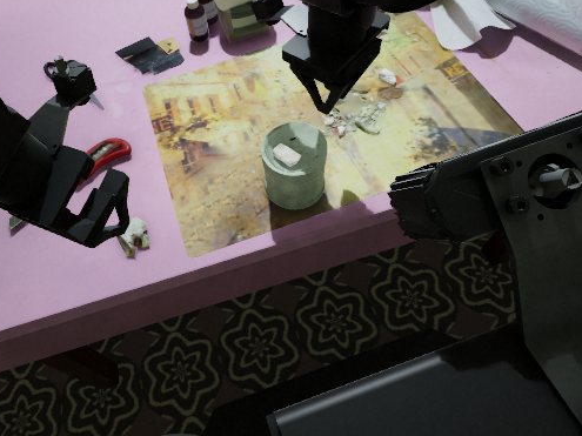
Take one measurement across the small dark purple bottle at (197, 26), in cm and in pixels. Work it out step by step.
Actual span ≈ 6.0 cm
Edge pixels: (194, 8), (200, 42)
Apparent span = √((200 − 194)² + (42 − 8)²) = 35 px
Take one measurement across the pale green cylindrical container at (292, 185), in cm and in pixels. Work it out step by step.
Actual span ≈ 10.9 cm
Edge pixels: (294, 122), (294, 209)
Apparent span = 209 − 122 = 87 px
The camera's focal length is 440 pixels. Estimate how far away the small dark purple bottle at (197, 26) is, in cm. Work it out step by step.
Distance from the camera = focal length × actual span / apparent span = 440 × 6.0 / 35 = 75.4 cm
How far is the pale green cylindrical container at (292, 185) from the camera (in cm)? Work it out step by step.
Distance from the camera = focal length × actual span / apparent span = 440 × 10.9 / 87 = 55.1 cm
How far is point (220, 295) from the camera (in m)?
0.614
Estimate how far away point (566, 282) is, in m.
0.165
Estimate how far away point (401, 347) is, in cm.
91.1
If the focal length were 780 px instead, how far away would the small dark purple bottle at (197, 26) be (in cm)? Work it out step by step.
Distance from the camera = focal length × actual span / apparent span = 780 × 6.0 / 35 = 133.7 cm
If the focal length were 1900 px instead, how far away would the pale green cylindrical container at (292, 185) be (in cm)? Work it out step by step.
Distance from the camera = focal length × actual span / apparent span = 1900 × 10.9 / 87 = 238.0 cm
